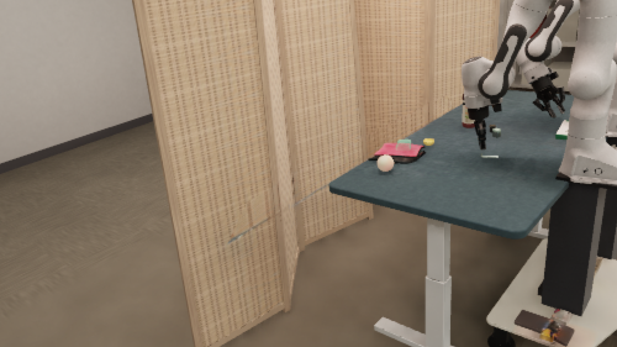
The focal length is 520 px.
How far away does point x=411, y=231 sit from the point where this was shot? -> Approximately 304cm
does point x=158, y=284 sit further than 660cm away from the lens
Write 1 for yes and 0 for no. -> 0
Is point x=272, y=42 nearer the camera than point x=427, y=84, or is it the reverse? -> Point x=272, y=42
